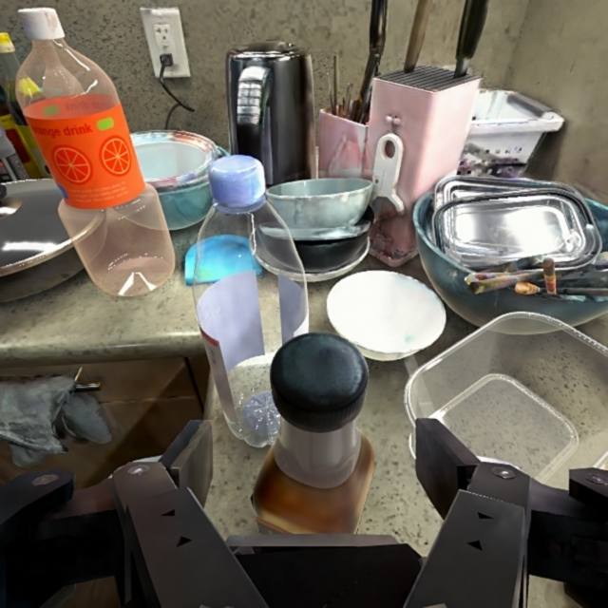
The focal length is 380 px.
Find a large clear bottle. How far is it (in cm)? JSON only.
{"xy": [123, 224], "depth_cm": 43.7}
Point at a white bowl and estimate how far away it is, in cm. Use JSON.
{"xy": [379, 307], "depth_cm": 46.3}
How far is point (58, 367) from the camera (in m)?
0.521
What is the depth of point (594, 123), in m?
0.619
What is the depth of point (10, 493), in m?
0.079
